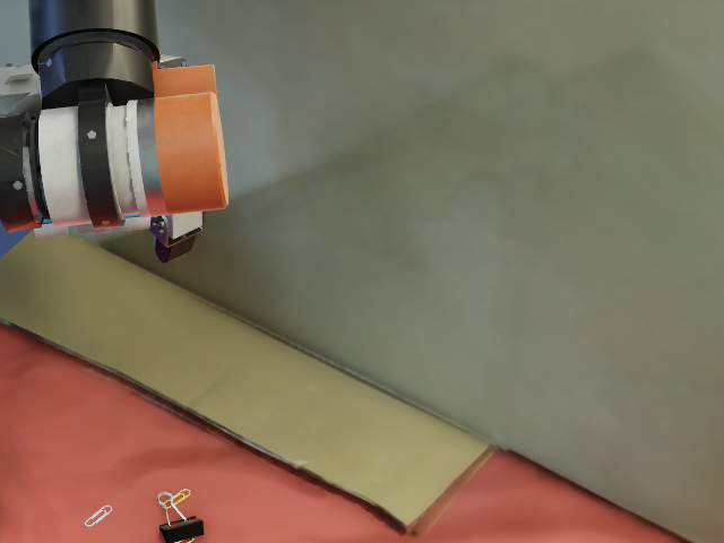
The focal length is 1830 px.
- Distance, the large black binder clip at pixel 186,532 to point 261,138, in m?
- 0.32 m
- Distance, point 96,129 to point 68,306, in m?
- 0.57 m
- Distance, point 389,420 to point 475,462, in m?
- 0.08 m
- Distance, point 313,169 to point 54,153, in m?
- 0.45 m
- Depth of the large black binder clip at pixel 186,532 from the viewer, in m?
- 1.39 m
